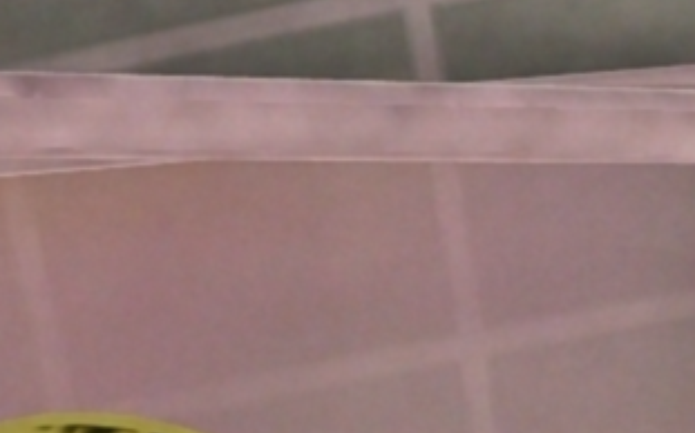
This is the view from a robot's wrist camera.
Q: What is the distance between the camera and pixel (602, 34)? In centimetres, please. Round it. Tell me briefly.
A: The distance between the lens and pixel (602, 34) is 18 cm.
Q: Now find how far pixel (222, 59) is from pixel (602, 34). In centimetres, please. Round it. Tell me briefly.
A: From pixel (602, 34) to pixel (222, 59) it is 4 cm.
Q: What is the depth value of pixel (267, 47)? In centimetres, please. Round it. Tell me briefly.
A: The estimated depth of pixel (267, 47) from the camera is 18 cm.
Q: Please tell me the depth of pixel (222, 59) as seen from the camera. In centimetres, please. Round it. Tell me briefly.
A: Seen from the camera, pixel (222, 59) lies at a depth of 18 cm.
